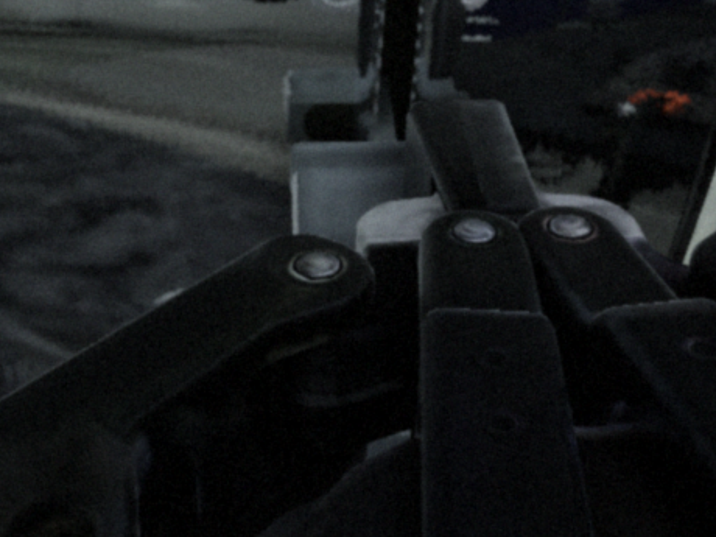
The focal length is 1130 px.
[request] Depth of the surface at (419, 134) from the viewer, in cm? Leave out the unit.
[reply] 15.7
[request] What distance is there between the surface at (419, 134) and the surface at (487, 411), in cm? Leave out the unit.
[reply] 7.1
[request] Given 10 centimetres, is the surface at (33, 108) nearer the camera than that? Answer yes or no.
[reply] no
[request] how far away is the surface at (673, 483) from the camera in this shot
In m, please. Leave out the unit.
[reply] 0.096
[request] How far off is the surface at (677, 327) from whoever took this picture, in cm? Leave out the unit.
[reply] 10.3
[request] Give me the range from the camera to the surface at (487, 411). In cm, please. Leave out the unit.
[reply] 9.2
